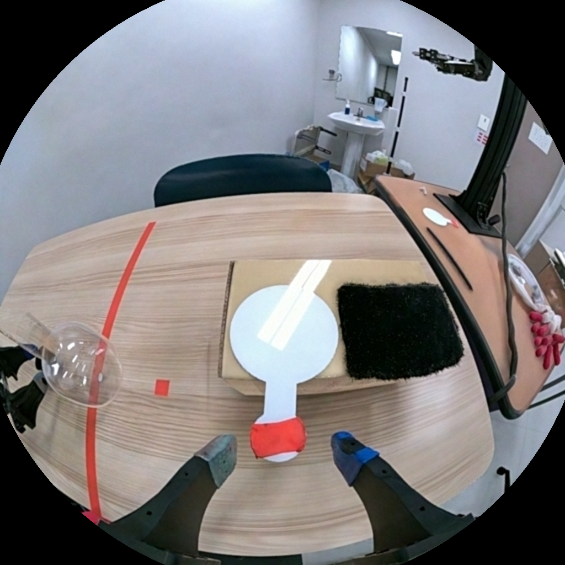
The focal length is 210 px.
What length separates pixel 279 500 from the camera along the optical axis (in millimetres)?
126

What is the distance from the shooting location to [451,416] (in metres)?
0.164

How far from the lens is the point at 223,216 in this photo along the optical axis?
0.388 m

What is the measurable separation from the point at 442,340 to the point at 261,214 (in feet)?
1.174

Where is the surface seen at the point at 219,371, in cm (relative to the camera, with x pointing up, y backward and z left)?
(-5.6, -12.0, 3.9)

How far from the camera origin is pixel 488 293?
27.2 cm

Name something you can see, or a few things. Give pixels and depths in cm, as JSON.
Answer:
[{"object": "clear round container", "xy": [76, 347], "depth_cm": 12.9}, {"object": "black fur cloth", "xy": [408, 324], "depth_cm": 13.2}, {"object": "white round paddle", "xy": [303, 327], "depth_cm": 13.6}]

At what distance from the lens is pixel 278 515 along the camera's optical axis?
11.4 centimetres

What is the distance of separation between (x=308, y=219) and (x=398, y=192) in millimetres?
310

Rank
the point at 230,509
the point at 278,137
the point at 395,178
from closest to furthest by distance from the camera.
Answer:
the point at 230,509 < the point at 395,178 < the point at 278,137

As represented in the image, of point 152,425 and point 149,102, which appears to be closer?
point 152,425

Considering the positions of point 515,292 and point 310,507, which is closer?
point 310,507

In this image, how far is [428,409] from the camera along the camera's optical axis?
17.6 cm

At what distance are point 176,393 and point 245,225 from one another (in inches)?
11.52

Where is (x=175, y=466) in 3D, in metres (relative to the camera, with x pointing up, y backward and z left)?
(-0.192, -0.140, 0.112)

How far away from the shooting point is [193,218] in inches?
15.21

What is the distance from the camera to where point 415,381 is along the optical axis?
20.0 cm

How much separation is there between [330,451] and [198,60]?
1443 mm
